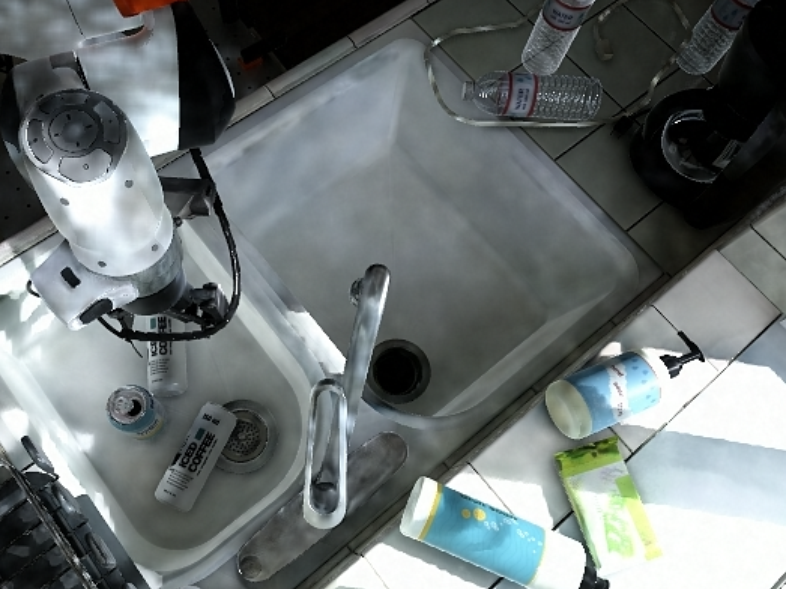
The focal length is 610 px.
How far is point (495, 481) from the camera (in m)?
0.677
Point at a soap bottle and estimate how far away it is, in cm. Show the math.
Location: (630, 370)
Endpoints: (551, 417), (666, 368)
Apparent size = √((666 − 551)² + (417 − 368)²) = 125 px
True size ≈ 13.0 cm
Depth = focal length × true size ÷ apparent size = 610 × 13.0 ÷ 125 = 63.4 cm
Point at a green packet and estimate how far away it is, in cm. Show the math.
Location: (588, 478)
Endpoints: (577, 516), (637, 494)
Apparent size = √((637 − 577)² + (516 − 494)²) = 64 px
True size ≈ 7.1 cm
Depth = focal length × true size ÷ apparent size = 610 × 7.1 ÷ 64 = 67.7 cm
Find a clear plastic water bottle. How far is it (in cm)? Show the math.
Location: (490, 89)
Endpoints: (473, 91), (601, 100)
Apparent size = √((601 − 473)² + (100 − 91)²) = 128 px
True size ≈ 18.5 cm
Depth = focal length × true size ÷ apparent size = 610 × 18.5 ÷ 128 = 88.2 cm
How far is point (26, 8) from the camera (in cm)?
69.7
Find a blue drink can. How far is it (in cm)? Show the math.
Location: (145, 418)
Endpoints: (119, 429), (153, 396)
Apparent size = √((153 − 119)² + (429 − 396)²) = 47 px
True size ≈ 6.3 cm
Depth = focal length × true size ÷ apparent size = 610 × 6.3 ÷ 47 = 81.8 cm
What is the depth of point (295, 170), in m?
1.048
